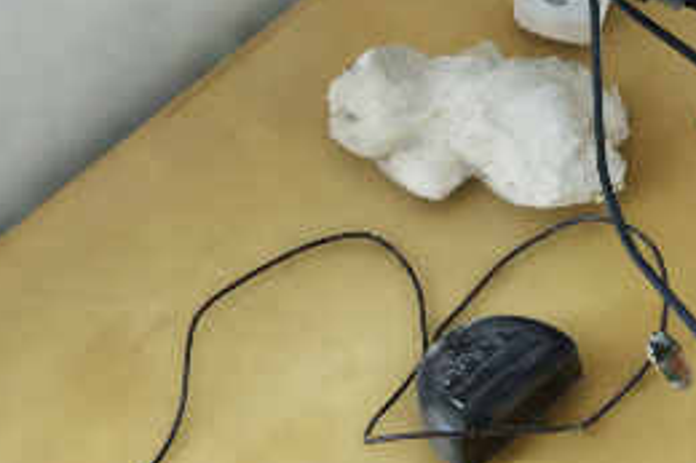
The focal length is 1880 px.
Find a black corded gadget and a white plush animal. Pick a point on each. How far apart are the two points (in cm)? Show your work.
Black corded gadget: pixel (480, 354), depth ≈ 108.3 cm
White plush animal: pixel (483, 129), depth ≈ 115.5 cm
Difference across the image ≈ 14.1 cm
Depth difference = 115.5 − 108.3 = 7.2 cm
Total distance = √(difference across the image² + depth difference²) = √(14.1² + 7.2²) = 15.8 cm
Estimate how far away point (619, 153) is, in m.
1.214
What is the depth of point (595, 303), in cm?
114.4
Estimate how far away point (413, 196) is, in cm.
121.1
